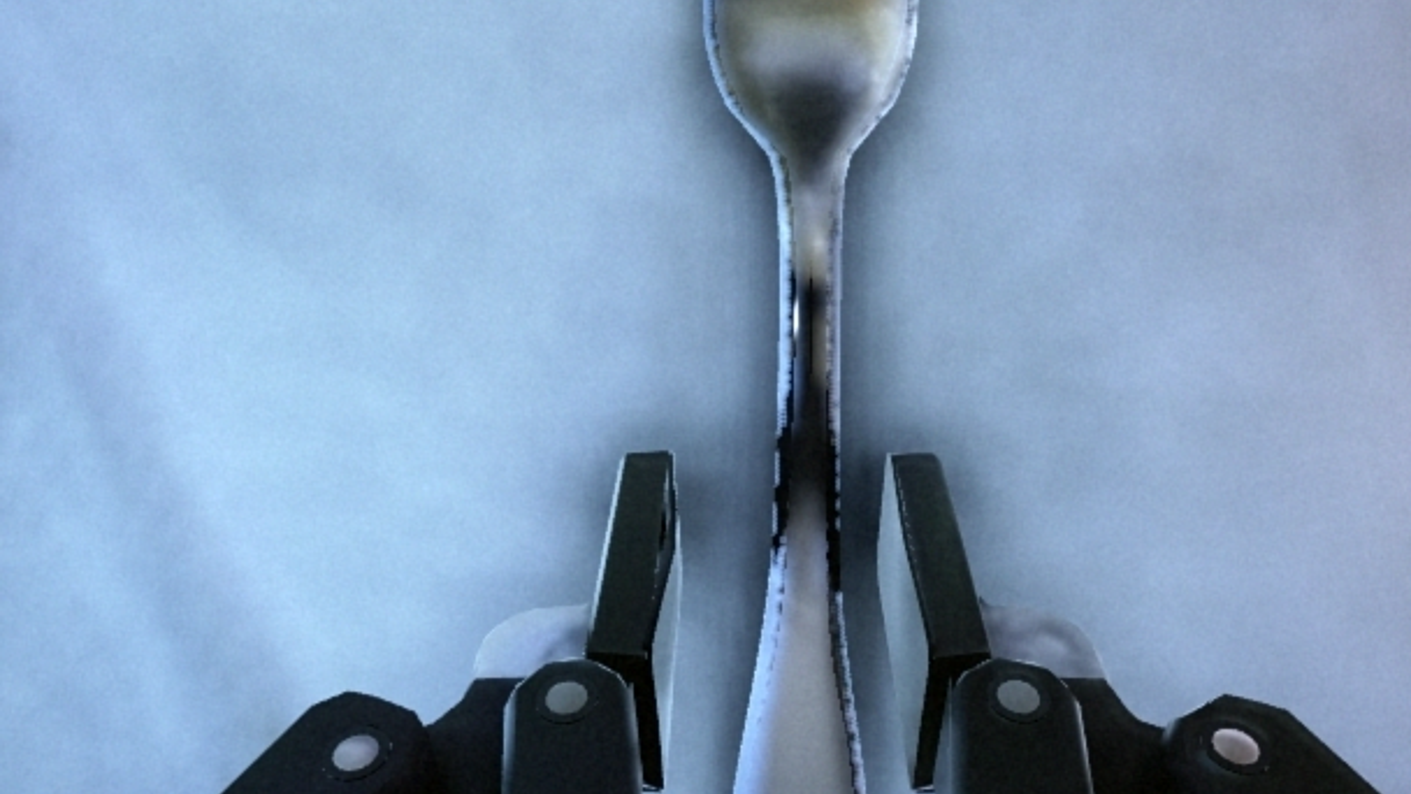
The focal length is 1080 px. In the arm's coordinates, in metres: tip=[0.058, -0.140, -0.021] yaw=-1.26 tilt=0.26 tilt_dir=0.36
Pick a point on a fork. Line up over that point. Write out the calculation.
Fork: pixel (801, 80)
Going straight down, the gripper lands at: (777, 496)
Gap right in the image ≈ 0.003 m
Gap up in the image ≈ 0.056 m
Image right, in the arm's axes = (cos(yaw), sin(yaw)) = (cos(-1.26), sin(-1.26)) = (0.306, -0.952)
Image up, in the arm's axes = (-sin(yaw), cos(yaw)) = (0.952, 0.306)
Move = gap right · image right + gap up · image up = 0.003 · (0.306, -0.952) + 0.056 · (0.952, 0.306) = (0.054, 0.014) m
New position = tip + move = (0.058, -0.140) + (0.054, 0.014) = (0.112, -0.126) m
Length of the move = √(0.054² + 0.014²) = 0.056 m
Lined up before moving (within 0.02 m)? 0.056 ≥ 0.02, so no
